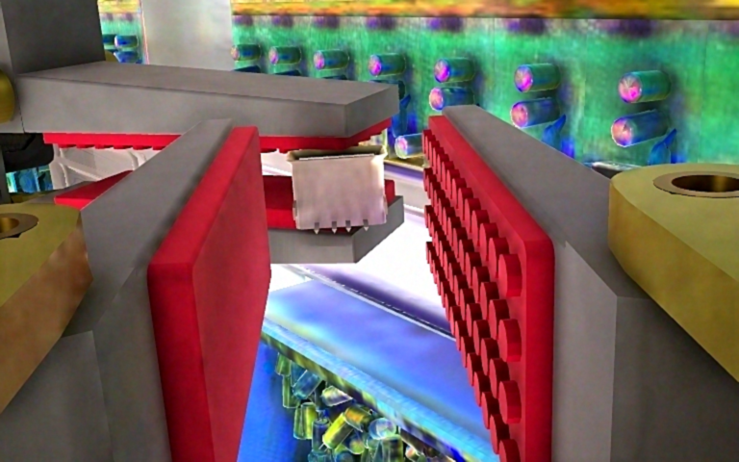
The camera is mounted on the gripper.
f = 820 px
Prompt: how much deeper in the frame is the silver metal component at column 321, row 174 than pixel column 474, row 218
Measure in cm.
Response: That's about 5 centimetres.

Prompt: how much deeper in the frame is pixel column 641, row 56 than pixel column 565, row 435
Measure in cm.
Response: That's about 12 centimetres.

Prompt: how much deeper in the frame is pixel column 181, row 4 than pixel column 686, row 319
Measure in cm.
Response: That's about 39 centimetres.

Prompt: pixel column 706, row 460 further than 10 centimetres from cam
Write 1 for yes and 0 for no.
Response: 0

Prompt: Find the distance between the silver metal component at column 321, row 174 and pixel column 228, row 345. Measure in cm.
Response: About 5 centimetres apart.

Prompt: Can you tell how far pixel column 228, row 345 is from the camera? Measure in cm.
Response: 7 centimetres or so.

